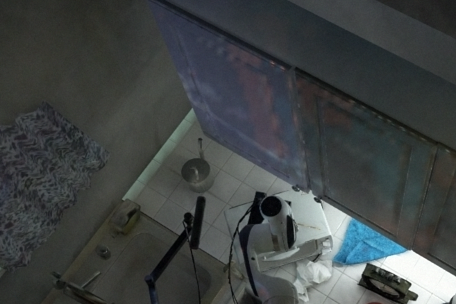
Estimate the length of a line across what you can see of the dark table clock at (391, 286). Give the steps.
Physical span: about 21.9 cm
Edges: (362, 272), (417, 298)
Apparent span = sqrt((417 - 362)^2 + (298 - 272)^2) = 61 px
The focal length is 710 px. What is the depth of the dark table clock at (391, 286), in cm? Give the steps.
Depth = focal length * physical span / apparent span = 710 * 21.9 / 61 = 254.9 cm
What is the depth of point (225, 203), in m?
2.919
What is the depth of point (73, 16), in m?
2.122
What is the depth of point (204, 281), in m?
2.978
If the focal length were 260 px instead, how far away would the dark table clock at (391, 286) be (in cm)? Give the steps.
Depth = focal length * physical span / apparent span = 260 * 21.9 / 61 = 93.3 cm
